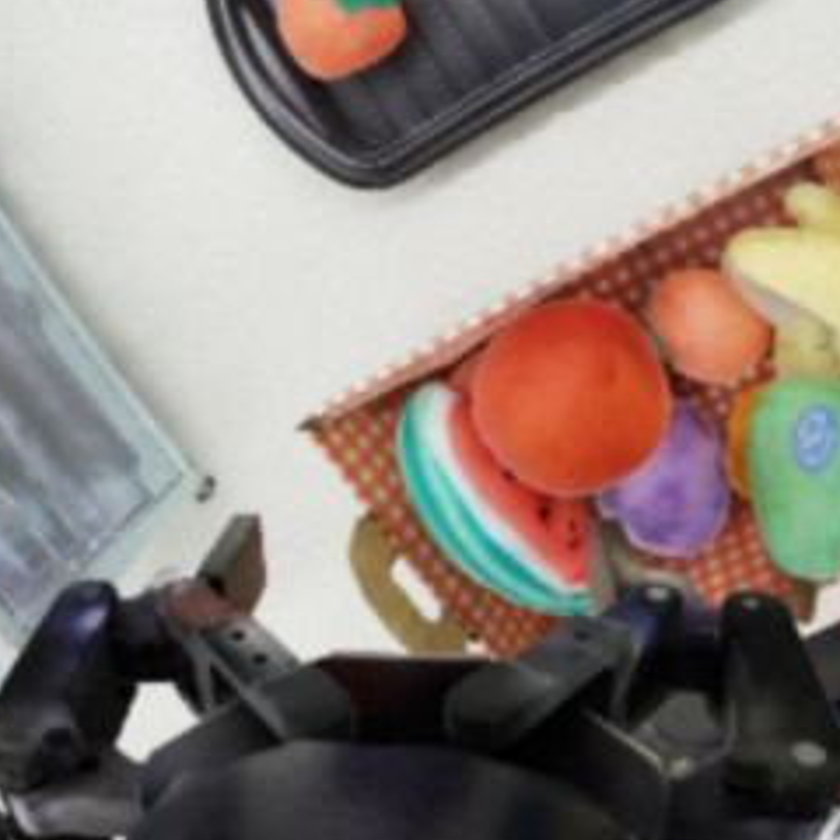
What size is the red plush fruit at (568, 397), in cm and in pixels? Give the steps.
Real size ~ 7.7 cm
Edge pixels: (476, 429), (661, 367)
Size in the image = sqrt((661 - 476)**2 + (429 - 367)**2) = 195 px
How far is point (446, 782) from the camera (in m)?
0.072
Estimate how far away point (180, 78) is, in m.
0.363
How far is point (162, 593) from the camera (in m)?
0.152
